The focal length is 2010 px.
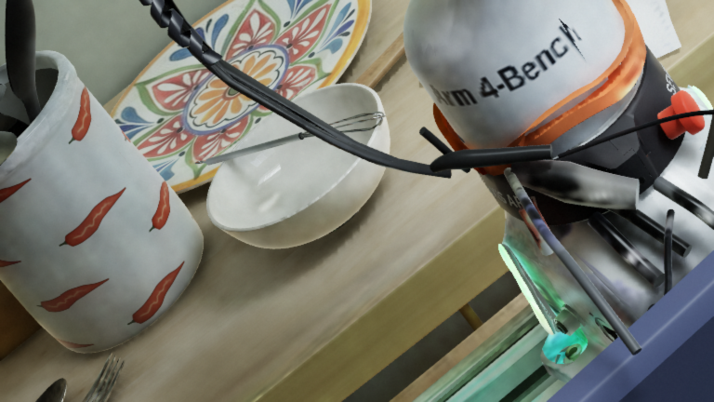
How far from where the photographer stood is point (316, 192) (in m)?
1.433

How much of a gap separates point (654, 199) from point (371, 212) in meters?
0.346

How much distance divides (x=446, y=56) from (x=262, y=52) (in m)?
0.614

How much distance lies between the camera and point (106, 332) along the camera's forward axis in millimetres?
1431

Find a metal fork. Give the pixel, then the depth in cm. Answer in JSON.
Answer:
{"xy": [108, 371], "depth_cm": 140.4}

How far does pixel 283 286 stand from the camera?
1.379 meters

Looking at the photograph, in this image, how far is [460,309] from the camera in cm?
136.5

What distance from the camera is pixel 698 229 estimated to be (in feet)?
3.483

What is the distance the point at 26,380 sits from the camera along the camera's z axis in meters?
1.482

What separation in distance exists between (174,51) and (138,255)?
1.133 ft

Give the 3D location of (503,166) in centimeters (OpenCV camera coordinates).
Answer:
(7.9, -1.9, 108.2)

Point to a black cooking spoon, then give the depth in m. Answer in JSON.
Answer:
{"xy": [23, 60], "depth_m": 1.305}

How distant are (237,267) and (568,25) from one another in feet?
1.494

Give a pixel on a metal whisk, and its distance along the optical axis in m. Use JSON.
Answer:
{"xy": [250, 151], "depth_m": 1.421}

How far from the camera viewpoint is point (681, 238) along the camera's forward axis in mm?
1062

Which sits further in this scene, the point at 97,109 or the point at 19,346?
the point at 19,346

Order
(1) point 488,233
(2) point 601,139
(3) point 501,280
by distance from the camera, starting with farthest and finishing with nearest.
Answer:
(3) point 501,280 > (1) point 488,233 > (2) point 601,139

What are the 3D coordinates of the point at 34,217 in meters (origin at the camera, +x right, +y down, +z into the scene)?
(-0.220, 0.011, 1.373)

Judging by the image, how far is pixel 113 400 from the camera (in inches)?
54.85

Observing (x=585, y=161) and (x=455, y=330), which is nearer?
(x=585, y=161)
